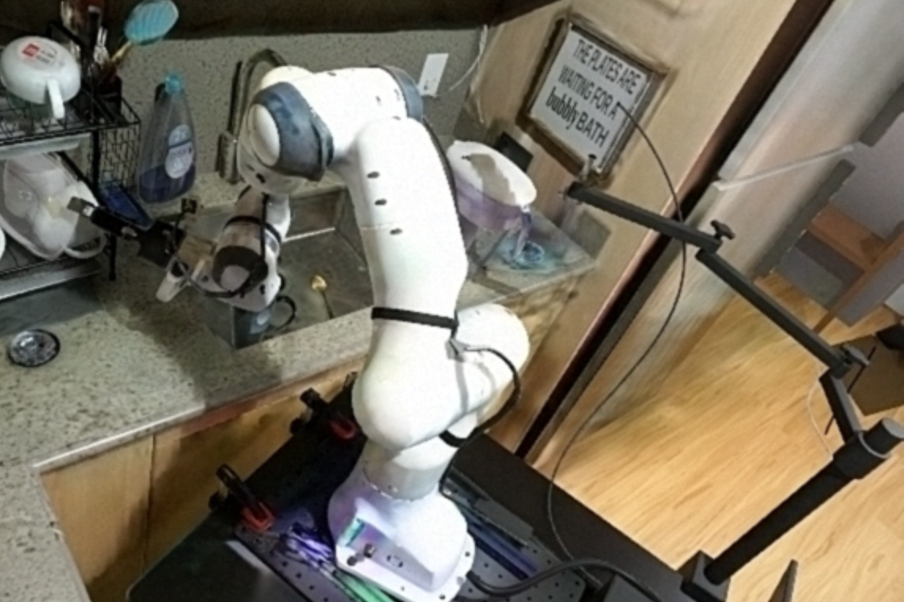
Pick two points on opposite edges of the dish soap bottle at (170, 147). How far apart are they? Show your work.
Actual span ≈ 11.3 cm
Edges: (143, 144), (197, 150)
Span in pixels = √((197 - 143)² + (150 - 144)²) = 54 px
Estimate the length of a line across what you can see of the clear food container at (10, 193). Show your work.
Actual span ≈ 13.8 cm
Edges: (3, 229), (56, 162)
Span in pixels = √((56 - 3)² + (229 - 162)²) = 85 px
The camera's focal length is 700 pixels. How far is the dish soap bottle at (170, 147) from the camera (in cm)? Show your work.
Depth = focal length × actual span / span in pixels = 700 × 11.3 / 54 = 146.5 cm
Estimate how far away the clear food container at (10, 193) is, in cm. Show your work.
Depth = focal length × actual span / span in pixels = 700 × 13.8 / 85 = 113.6 cm
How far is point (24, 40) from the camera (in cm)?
103.3
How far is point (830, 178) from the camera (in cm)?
195.9
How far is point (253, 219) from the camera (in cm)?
112.3
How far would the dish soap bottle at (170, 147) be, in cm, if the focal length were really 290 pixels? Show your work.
Depth = focal length × actual span / span in pixels = 290 × 11.3 / 54 = 60.7 cm
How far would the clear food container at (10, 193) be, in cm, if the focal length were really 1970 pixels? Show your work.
Depth = focal length × actual span / span in pixels = 1970 × 13.8 / 85 = 319.8 cm
